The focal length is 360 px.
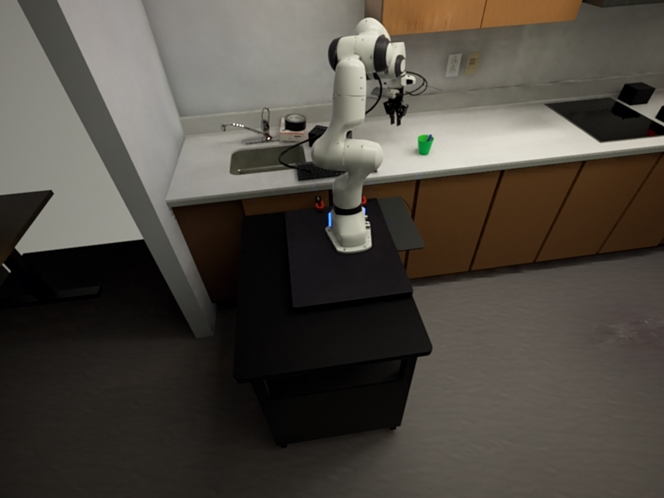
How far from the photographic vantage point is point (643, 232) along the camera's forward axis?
2.220 meters

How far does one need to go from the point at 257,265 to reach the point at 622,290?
222.1 cm

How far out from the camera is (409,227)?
5.052ft

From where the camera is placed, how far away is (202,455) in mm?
1609

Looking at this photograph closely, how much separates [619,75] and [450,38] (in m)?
1.130

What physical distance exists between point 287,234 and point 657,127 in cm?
199.9

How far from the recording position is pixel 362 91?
1.164 m

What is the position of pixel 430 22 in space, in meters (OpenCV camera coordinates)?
(0.411, -0.946, 1.526)

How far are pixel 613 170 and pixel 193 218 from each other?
6.901 feet

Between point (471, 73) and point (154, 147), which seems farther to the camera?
point (471, 73)

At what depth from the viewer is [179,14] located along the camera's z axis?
1.669 m

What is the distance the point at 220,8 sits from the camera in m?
1.678

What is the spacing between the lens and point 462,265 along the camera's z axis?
218.8 cm

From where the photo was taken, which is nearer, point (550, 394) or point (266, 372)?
point (266, 372)

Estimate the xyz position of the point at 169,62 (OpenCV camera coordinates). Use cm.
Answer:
(-80.2, -91.8, 179.5)

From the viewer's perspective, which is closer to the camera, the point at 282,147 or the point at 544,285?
the point at 282,147

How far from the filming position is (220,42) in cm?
176.9
